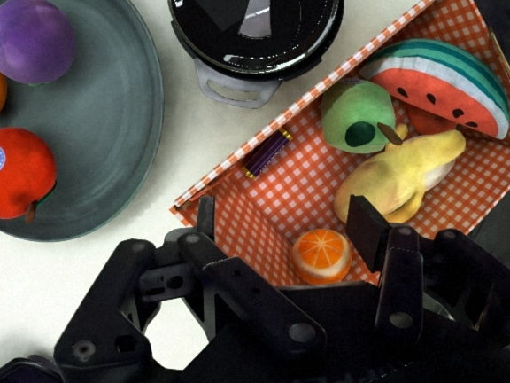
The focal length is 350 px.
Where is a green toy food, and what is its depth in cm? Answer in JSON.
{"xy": [363, 122], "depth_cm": 22.4}
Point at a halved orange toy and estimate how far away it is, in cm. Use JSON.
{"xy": [330, 255], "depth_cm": 27.6}
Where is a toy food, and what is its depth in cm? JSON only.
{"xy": [437, 85], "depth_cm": 22.6}
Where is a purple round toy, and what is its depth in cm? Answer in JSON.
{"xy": [31, 27], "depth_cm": 19.8}
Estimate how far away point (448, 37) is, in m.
0.242
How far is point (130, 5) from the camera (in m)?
0.241
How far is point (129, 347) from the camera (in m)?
0.073
